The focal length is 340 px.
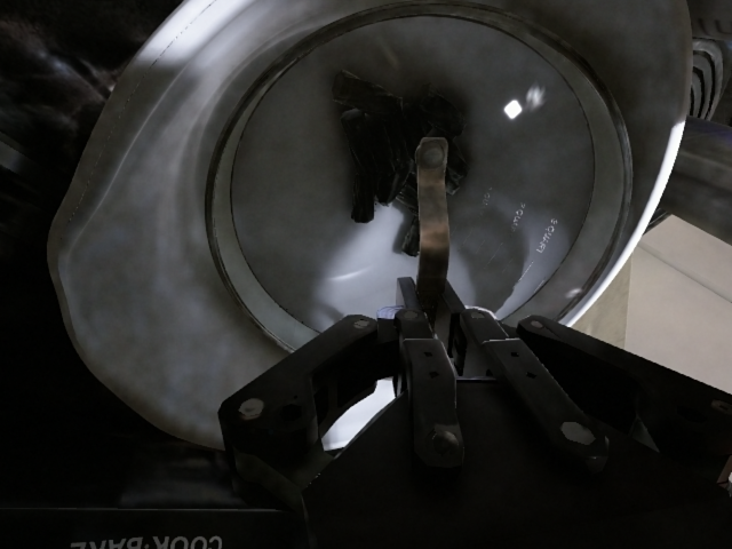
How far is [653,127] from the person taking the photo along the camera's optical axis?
15.5 cm

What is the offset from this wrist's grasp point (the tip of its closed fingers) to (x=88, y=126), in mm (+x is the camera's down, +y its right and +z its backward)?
(-89, -173, -9)

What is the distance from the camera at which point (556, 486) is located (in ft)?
0.210

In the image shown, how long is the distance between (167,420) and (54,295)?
4.20 inches

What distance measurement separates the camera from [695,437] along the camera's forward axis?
3.03 inches

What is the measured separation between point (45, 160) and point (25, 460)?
14.7 cm

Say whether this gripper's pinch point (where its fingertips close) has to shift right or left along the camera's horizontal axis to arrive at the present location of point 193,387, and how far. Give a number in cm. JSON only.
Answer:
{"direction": "left", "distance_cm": 11.1}

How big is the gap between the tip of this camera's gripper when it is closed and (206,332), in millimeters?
118

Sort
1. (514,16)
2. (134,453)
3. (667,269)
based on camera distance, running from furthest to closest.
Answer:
1. (667,269)
2. (134,453)
3. (514,16)

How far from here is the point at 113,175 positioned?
8.5 cm

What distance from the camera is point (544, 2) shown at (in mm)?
125

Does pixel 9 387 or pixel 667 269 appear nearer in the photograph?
pixel 9 387

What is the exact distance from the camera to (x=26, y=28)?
150 millimetres

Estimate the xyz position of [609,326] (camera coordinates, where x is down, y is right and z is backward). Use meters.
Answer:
(0.122, 0.569, -0.794)

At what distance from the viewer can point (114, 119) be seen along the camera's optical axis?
7.6 cm

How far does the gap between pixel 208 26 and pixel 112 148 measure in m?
0.035

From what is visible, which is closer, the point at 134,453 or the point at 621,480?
the point at 621,480

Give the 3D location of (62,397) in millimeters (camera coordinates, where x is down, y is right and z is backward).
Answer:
(58, -142, -159)

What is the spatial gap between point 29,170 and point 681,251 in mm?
1806

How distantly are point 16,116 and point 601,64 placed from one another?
27.3 cm

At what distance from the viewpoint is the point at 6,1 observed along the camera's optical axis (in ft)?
0.469

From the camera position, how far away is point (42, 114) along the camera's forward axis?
169 mm

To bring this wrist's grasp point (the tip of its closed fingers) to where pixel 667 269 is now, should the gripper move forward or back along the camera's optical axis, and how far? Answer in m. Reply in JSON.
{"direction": "forward", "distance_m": 1.008}

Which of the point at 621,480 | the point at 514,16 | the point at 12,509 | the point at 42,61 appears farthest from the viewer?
the point at 42,61

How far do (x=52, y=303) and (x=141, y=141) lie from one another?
153 mm

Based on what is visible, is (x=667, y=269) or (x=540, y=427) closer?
(x=540, y=427)

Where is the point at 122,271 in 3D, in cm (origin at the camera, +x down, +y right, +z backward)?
(-0.1, -9.2, -12.8)
